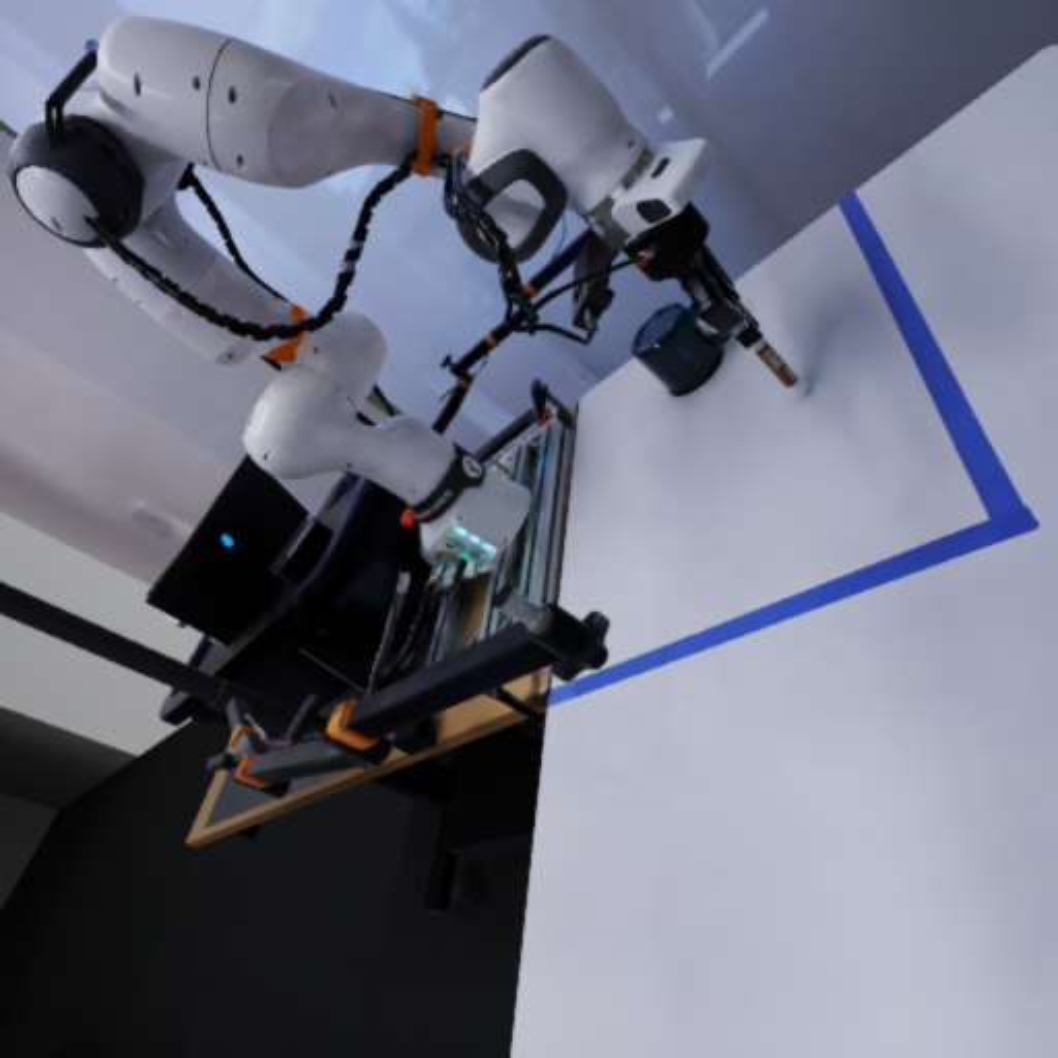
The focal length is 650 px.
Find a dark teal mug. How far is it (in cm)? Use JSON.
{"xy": [689, 346], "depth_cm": 89.0}
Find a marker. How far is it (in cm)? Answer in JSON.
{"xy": [790, 379], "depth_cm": 73.0}
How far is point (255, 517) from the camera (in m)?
1.22
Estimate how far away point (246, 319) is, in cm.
76.0
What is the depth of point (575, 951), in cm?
58.0
